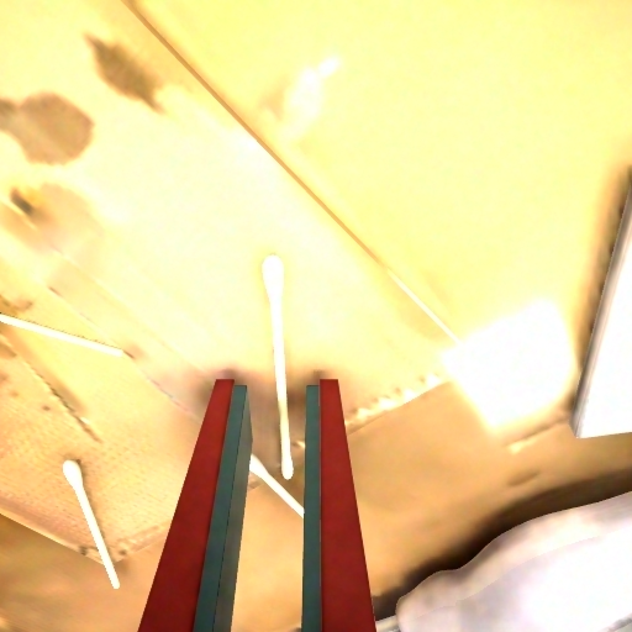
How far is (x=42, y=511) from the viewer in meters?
0.17

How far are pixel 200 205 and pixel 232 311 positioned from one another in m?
0.03

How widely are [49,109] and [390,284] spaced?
72mm

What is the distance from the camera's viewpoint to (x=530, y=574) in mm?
152

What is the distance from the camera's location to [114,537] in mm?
177

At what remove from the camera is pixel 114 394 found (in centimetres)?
13.9

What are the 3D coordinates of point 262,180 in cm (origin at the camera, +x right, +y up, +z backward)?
(-1.0, 2.5, -10.6)

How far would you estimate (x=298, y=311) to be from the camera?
0.407ft

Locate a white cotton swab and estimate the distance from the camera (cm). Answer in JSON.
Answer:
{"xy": [273, 269], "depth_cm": 11.3}

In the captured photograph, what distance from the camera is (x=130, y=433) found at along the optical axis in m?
0.15

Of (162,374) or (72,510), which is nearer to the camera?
(162,374)

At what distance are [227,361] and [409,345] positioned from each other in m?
0.04

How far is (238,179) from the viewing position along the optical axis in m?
0.10

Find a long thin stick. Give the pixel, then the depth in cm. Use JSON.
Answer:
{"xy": [89, 343], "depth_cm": 12.7}

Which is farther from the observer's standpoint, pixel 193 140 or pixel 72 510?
pixel 72 510

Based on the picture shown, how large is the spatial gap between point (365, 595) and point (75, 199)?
0.288ft

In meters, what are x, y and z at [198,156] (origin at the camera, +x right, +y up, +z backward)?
(-0.022, 0.029, -0.103)

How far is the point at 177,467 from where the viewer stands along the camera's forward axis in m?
0.16

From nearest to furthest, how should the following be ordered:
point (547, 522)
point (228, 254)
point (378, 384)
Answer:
point (228, 254) → point (378, 384) → point (547, 522)
